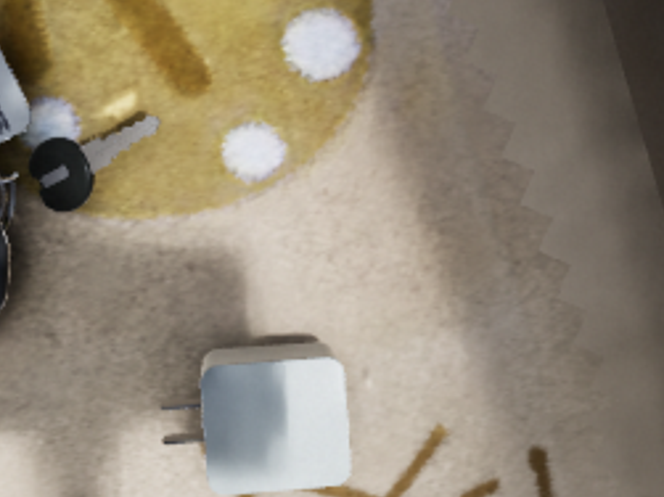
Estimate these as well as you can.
* **measured depth of the spot at <125, 432>:** 242 mm
* **measured depth of the white square charger adapter at <263, 440>:** 218 mm
* **measured depth of the spot at <509, 99>:** 240 mm
* **measured depth of the spot at <59, 366>:** 227 mm
